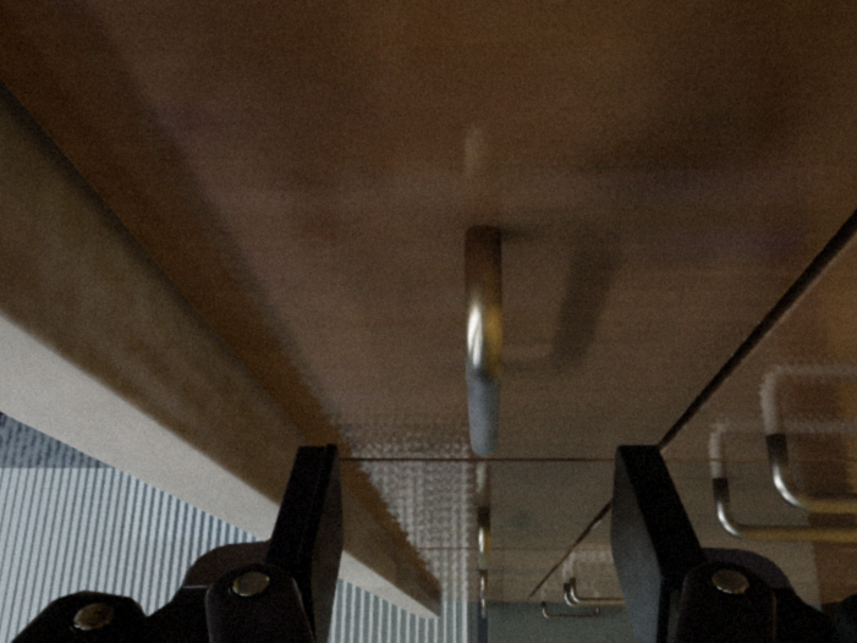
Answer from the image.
Question: How far is the point at (424,500) beyond where the jaws currently end, along the gripper axis? A rough figure will do.
Answer: roughly 35 cm

Question: Would the tool's pointing direction hit within 5 cm of the point at (608,298)? (yes/no)
Answer: yes

Question: How far to the left or right of where the gripper is pointing is the point at (424,500)? A rough figure will do.
Answer: 2 cm left

Question: Along the line the hand is pointing, how far ahead of the fingertips does the point at (608,298) lie? A rough figure will do.
Answer: roughly 8 cm

